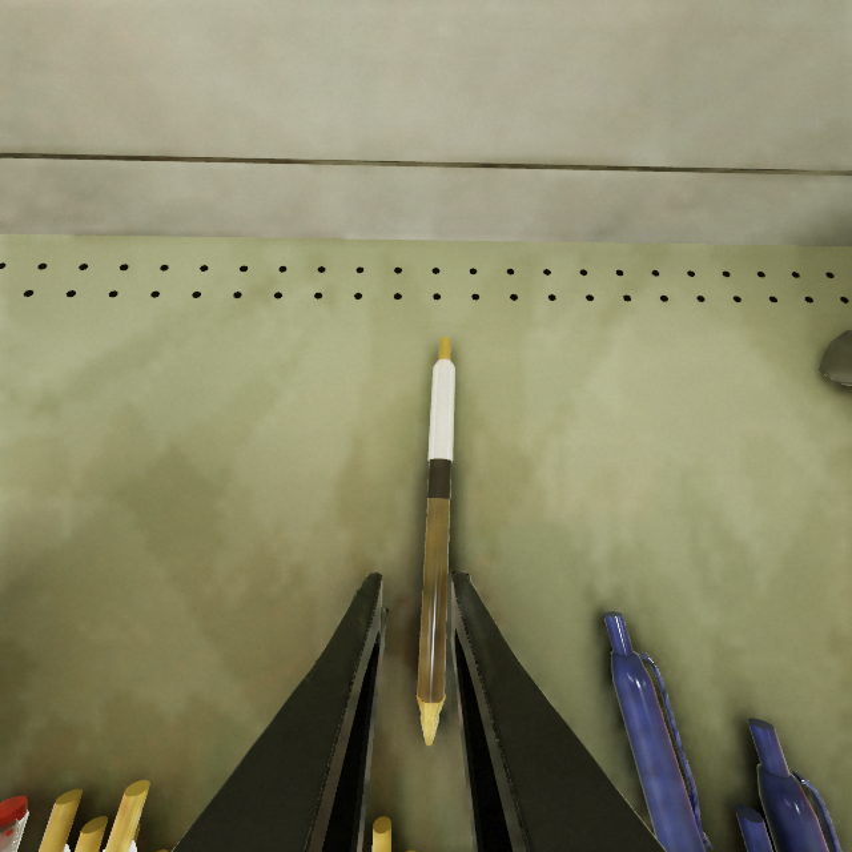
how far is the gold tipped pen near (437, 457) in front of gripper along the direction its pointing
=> Roughly 0.036 m.
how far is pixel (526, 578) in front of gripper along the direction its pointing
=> Roughly 0.013 m.
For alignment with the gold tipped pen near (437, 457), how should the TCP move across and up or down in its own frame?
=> 0.008 m right and 0.025 m up.
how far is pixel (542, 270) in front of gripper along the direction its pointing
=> Roughly 0.114 m.
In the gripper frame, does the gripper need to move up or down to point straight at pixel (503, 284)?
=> Up.
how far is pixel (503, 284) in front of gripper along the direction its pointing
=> Roughly 0.108 m.
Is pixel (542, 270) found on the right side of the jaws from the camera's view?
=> Yes.
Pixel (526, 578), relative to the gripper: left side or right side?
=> Right.
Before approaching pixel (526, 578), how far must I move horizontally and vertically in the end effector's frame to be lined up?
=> 0.041 m right and 0.014 m down.
